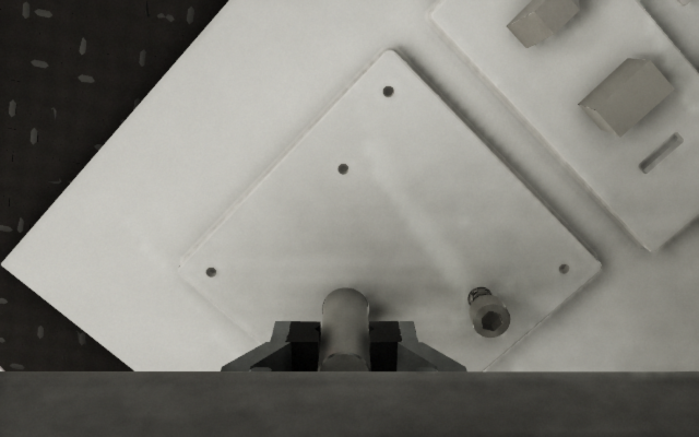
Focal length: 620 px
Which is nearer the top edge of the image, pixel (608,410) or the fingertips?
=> the fingertips
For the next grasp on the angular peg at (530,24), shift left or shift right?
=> right
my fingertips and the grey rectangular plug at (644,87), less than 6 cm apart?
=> no
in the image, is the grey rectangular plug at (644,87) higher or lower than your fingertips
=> higher
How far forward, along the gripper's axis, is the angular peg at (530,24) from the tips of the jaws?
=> 0.5 in
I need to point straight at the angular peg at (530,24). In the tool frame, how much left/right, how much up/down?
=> 2.2 in to the right; 3.9 in up
